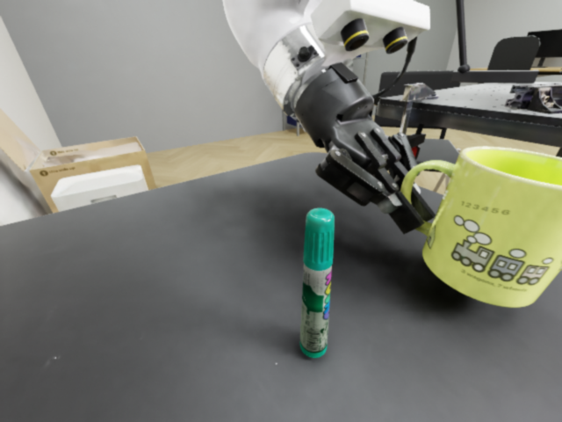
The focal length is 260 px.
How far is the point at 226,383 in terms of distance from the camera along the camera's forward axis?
17.5 centimetres

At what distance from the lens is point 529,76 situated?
689mm

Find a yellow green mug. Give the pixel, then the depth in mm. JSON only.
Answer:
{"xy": [509, 221], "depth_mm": 160}

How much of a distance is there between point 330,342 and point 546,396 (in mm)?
136

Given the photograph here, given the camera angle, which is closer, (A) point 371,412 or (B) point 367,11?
(A) point 371,412

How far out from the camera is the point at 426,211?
0.807 feet

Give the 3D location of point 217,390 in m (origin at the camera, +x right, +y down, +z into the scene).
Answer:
(-0.043, 0.120, 0.171)

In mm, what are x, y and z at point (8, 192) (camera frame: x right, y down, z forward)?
(-1369, -90, 1283)

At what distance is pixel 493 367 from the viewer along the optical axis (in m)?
0.179

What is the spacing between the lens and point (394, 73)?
1607 millimetres

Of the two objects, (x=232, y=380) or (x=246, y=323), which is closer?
(x=232, y=380)

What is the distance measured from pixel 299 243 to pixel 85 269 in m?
0.237

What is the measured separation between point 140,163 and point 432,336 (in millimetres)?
1678

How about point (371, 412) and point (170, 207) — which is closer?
point (371, 412)

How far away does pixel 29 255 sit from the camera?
30.3 cm

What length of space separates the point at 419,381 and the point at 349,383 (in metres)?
0.047

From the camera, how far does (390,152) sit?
0.842 feet

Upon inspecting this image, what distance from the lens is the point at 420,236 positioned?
310mm
